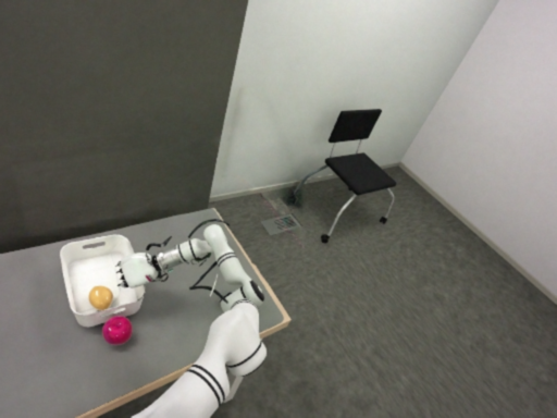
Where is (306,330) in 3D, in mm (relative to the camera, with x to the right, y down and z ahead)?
(169, 739, 2168)

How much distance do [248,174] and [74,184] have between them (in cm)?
154.3

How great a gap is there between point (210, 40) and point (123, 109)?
0.391 meters

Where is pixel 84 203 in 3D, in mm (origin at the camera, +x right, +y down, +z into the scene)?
(-782, -24, 1434)

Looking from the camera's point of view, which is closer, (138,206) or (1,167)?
(1,167)

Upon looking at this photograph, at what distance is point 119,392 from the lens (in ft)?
3.170

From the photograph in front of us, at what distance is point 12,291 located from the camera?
42.62 inches

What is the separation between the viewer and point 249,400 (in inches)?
70.48

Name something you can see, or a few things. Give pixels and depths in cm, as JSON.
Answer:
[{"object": "office chair", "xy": [347, 168], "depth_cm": 274.4}, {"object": "yellow lemon", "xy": [99, 296], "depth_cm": 107.9}, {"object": "pink apple", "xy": [111, 329], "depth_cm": 101.4}]

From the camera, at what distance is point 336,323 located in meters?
2.263

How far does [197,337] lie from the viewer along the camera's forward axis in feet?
3.725

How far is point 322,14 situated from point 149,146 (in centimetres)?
139.5

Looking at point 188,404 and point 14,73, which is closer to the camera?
point 188,404

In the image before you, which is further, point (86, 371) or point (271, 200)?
point (271, 200)

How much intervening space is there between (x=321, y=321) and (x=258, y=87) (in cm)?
153.1

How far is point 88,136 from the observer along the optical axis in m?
1.253

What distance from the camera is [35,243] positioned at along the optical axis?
4.712 ft

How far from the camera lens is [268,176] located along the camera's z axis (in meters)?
2.935
